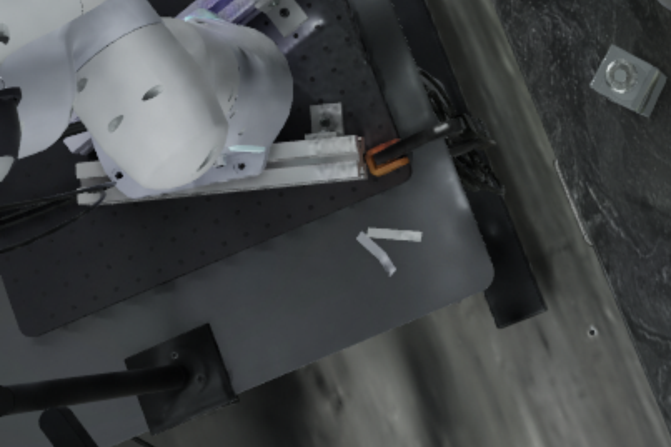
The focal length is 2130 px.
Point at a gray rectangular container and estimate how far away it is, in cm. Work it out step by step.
Pixel: (616, 84)
Edge pixels: (617, 103), (640, 60)
Size in the image = sqrt((640 - 617)^2 + (103 - 60)^2) = 49 px
Actual size: about 4.5 cm
Distance from the camera = focal length * actual size / size in the image = 2130 * 4.5 / 49 = 195.6 cm
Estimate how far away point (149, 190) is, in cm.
223.4
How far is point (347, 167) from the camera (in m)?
2.224
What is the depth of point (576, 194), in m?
2.136
